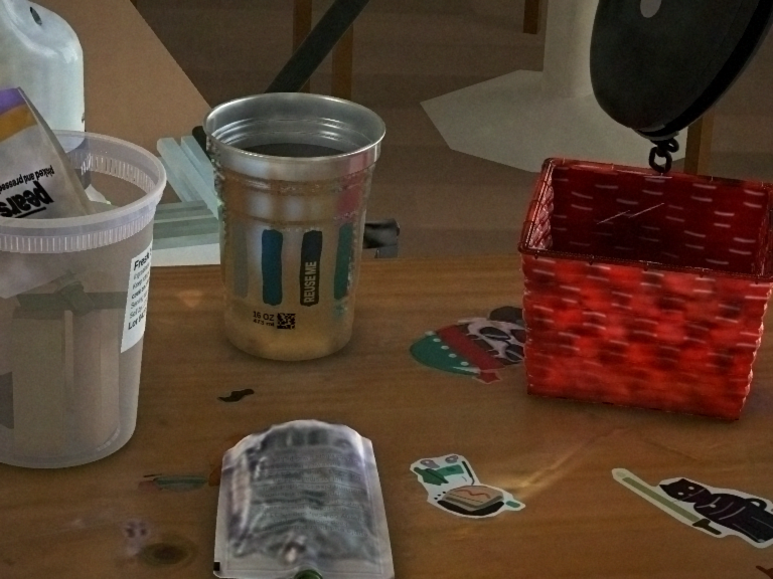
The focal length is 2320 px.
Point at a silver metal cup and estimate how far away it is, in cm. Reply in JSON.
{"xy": [290, 148], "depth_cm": 127.5}
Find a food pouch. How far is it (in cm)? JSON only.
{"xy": [280, 514], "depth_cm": 107.0}
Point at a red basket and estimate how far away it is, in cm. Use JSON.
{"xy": [640, 251], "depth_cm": 129.9}
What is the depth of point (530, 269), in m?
1.19
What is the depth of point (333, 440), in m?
1.11
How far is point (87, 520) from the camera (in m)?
1.09
